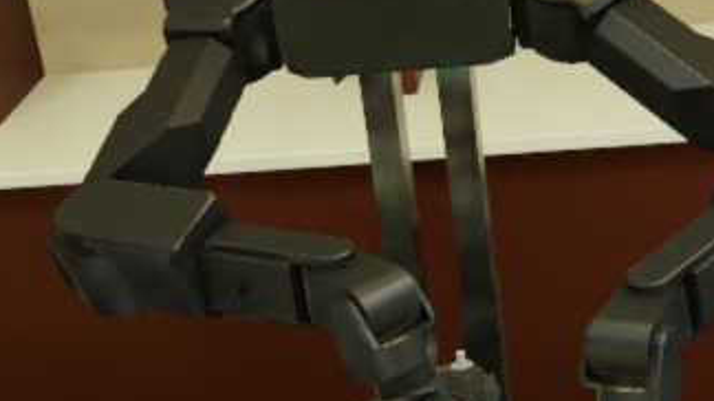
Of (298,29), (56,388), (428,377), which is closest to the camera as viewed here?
(428,377)

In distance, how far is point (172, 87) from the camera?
1.668 meters

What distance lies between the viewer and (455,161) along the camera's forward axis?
6.314 ft

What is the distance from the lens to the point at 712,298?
1406 millimetres

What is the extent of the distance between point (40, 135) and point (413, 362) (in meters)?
1.765

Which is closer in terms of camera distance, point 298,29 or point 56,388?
point 298,29

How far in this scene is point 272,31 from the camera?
1766mm

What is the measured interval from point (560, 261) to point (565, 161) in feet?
0.632

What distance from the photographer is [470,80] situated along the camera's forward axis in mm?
1882

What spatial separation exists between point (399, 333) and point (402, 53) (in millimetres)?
461

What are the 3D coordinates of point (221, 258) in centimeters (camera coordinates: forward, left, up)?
(144.6, 12.5, -5.4)

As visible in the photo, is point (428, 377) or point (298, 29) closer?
point (428, 377)

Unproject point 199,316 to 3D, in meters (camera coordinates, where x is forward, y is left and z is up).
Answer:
(1.487, 0.150, -0.110)

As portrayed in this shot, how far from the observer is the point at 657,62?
5.278ft

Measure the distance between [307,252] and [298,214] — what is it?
1.400 metres

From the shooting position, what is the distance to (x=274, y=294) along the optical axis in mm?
1430

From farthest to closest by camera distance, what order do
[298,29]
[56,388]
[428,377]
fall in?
1. [56,388]
2. [298,29]
3. [428,377]

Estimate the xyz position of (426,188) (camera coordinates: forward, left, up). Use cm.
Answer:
(274.8, -12.2, 2.1)

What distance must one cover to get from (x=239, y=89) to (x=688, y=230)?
54.9cm

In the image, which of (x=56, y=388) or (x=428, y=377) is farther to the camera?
(x=56, y=388)

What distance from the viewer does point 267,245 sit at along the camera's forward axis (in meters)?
1.429

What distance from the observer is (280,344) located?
115.06 inches

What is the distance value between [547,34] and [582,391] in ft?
4.260
